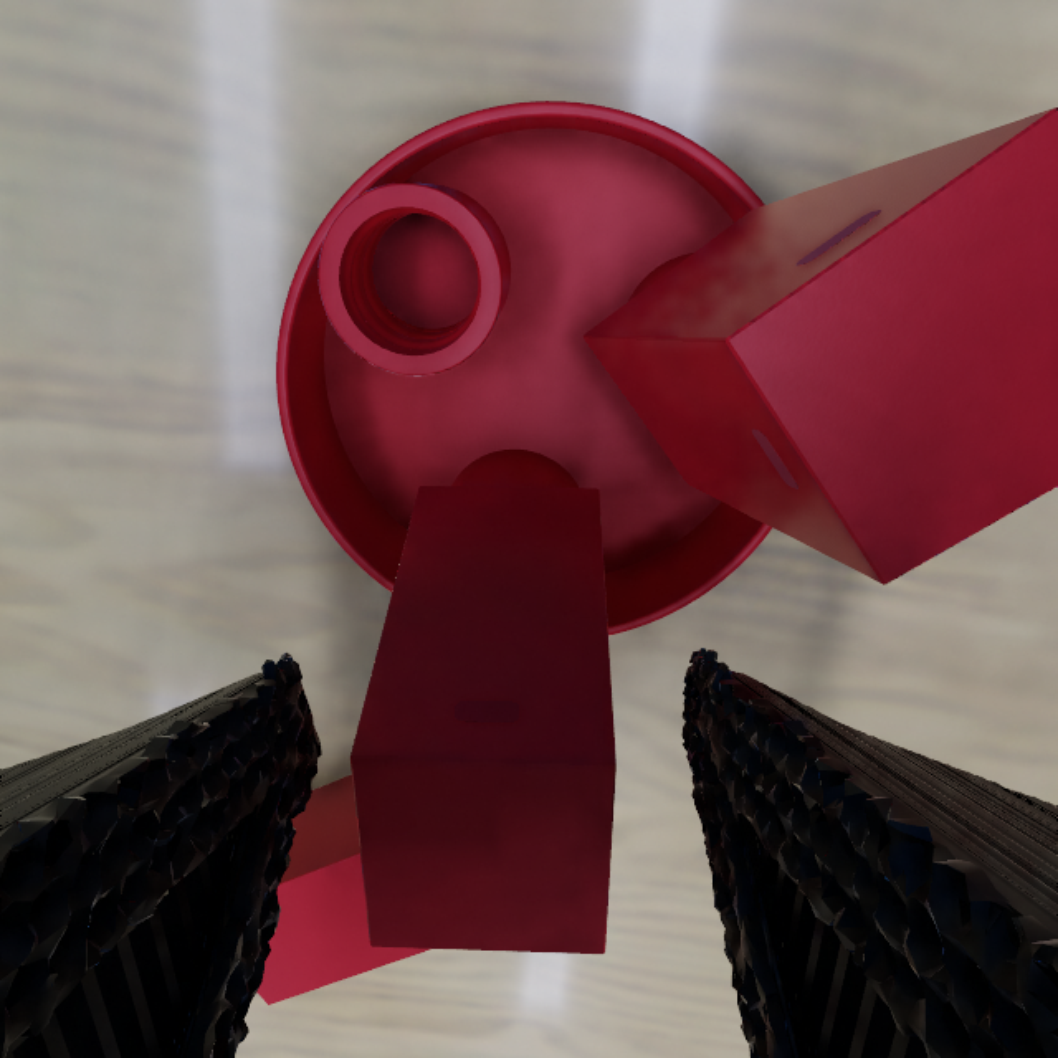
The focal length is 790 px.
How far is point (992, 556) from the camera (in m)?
0.19
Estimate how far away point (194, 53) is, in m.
0.15
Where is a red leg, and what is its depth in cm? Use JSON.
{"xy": [513, 769], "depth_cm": 10.3}
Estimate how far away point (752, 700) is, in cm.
8.3
